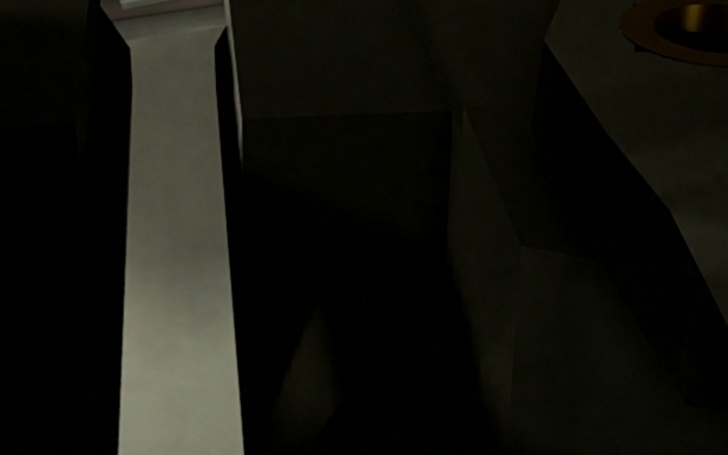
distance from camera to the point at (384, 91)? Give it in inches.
2.3 inches
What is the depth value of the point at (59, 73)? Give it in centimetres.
5.9 centimetres
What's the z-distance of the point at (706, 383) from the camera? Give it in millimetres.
36 millimetres
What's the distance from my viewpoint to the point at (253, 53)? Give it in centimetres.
6.1 centimetres
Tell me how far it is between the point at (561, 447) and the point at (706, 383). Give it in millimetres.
12 millimetres
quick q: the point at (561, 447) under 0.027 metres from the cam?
no
